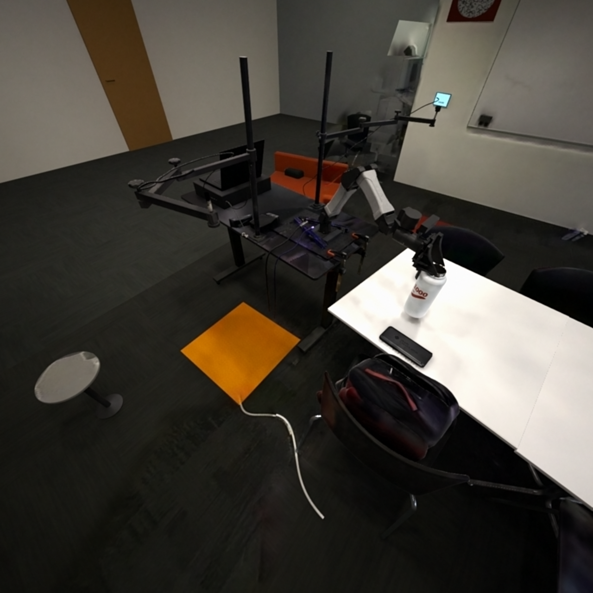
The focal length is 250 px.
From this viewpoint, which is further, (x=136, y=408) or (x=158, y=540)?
(x=136, y=408)

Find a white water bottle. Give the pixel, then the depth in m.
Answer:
(419, 295), 0.965 m

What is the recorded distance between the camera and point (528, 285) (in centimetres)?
136.2

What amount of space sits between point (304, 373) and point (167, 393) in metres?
0.885

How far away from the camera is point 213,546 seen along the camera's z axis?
1125 mm

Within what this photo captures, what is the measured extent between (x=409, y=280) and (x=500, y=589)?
4.390ft

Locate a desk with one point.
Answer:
[279,205]

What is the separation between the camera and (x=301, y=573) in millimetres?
1072

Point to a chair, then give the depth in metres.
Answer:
(401,469), 0.735 metres

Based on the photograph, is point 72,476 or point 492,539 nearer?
point 492,539

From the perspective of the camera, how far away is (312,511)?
1.211 m

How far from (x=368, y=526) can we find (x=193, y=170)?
5.173 ft

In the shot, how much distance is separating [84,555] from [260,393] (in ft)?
3.282

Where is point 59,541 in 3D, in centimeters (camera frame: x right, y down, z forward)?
(-106.0, 109.6, 113.1)

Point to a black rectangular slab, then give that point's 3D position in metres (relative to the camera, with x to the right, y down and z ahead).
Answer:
[396, 344], at (0.392, 0.187, 0.989)

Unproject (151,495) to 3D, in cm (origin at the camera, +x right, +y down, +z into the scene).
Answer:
(-71.5, 98.1, 124.6)

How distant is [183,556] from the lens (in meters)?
1.104

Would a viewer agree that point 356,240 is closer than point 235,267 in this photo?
Yes

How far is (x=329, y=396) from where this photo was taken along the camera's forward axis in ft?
2.865

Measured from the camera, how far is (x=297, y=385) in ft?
5.393

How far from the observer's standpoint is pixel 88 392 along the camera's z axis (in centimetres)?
136.7
